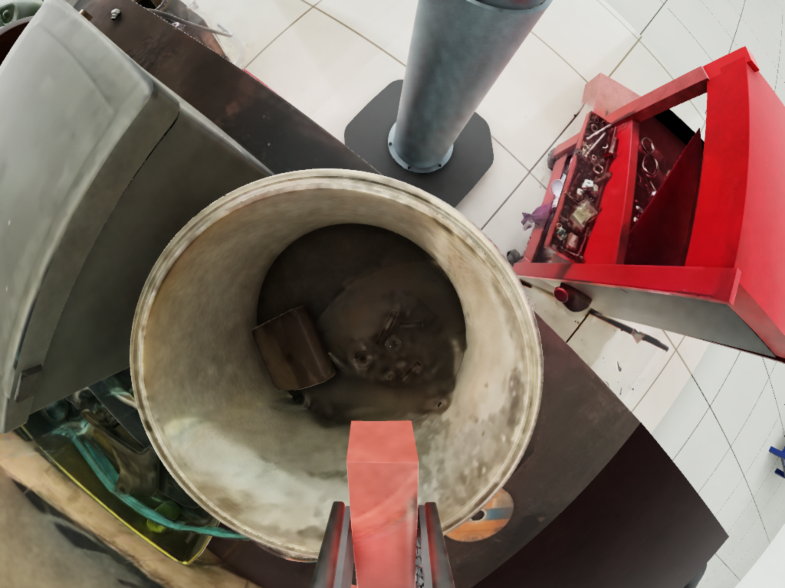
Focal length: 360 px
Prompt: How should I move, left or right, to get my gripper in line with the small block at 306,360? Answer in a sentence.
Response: Relative to the gripper, the small block at 306,360 is on the left.

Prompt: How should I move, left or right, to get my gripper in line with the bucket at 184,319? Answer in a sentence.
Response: Relative to the gripper, the bucket at 184,319 is on the left.

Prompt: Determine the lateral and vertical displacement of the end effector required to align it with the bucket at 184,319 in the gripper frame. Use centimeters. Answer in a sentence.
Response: The sideways and vertical offset from the gripper's axis to the bucket at 184,319 is 10.9 centimeters to the left and 5.6 centimeters up.

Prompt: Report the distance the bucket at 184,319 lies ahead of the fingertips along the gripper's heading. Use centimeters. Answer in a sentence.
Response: The fingertips would come level with the bucket at 184,319 after a forward move of 7.3 centimeters.

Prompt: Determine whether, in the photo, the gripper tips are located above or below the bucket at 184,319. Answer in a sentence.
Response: In the photo, the gripper tips are below the bucket at 184,319.

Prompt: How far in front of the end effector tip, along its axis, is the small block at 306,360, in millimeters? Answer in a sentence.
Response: The approach depth from the fingertips to the small block at 306,360 is about 161 millimeters.

